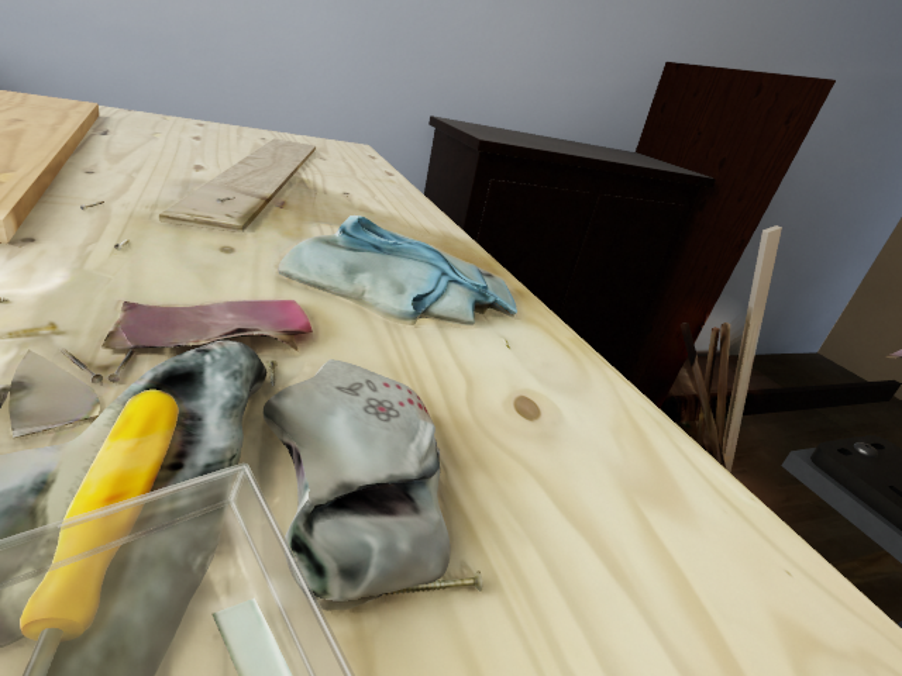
Query: The grey rag near [372, 541] width, in mm? Format: JSON
Result: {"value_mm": 57}
Query: How much does the blue cloth near [379, 265] measure along its longest side, in mm? Format: JSON
Result: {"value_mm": 164}
Query: Along the viewing direction, how far away is the magenta sandpaper sheet near [124, 333], in mm? Format: JSON
Result: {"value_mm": 278}
